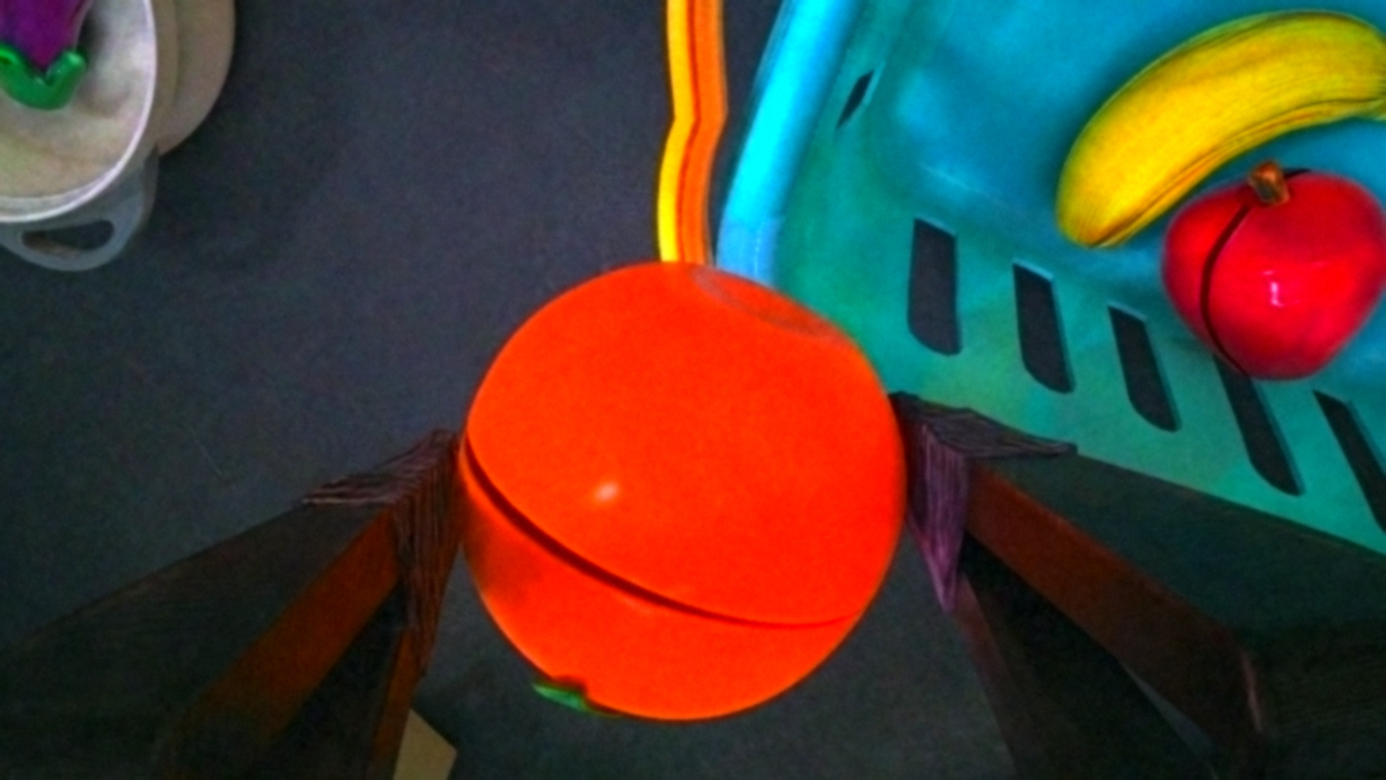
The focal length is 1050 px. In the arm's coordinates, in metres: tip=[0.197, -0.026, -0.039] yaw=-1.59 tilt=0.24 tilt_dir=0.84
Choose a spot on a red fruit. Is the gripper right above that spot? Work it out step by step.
Red fruit: pixel (1313, 301)
Where the gripper would land: (689, 379)
Error right in the picture: about 0.138 m
Error up in the picture: about -0.025 m (measured in the arm's xy plane; from this camera angle, the point appears above the landing spot)
Picture right, in the arm's axes = (cos(yaw), sin(yaw)) = (cos(-1.59), sin(-1.59)) = (-0.019, -1.000)
Picture up, in the arm's axes = (-sin(yaw), cos(yaw)) = (1.000, -0.019)
Move = error right * picture right + error up * picture up = 0.138 * (-0.019, -1.000) + (-0.025) * (1.000, -0.019) = (-0.028, -0.138) m
Goal = tip + move = (0.197, -0.026) + (-0.028, -0.138) = (0.169, -0.164) m
Distance to move = sqrt((-0.028)^2 + (-0.138)^2) = 0.141 m
Lined up (within 0.02 m)? 0.141 >= 0.02, so no
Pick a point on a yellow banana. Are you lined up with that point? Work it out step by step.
Yellow banana: pixel (1228, 113)
Where the gripper would land: (689, 379)
Error right in the picture: about 0.118 m
Error up in the picture: about 0.016 m
Picture right, in the arm's axes = (cos(yaw), sin(yaw)) = (cos(-1.59), sin(-1.59)) = (-0.019, -1.000)
Picture up, in the arm's axes = (-sin(yaw), cos(yaw)) = (1.000, -0.019)
Move = error right * picture right + error up * picture up = 0.118 * (-0.019, -1.000) + 0.016 * (1.000, -0.019) = (0.014, -0.118) m
Goal = tip + move = (0.197, -0.026) + (0.014, -0.118) = (0.211, -0.144) m
Distance to move = sqrt(0.014^2 + (-0.118)^2) = 0.119 m
Lined up (within 0.02 m)? 0.119 >= 0.02, so no
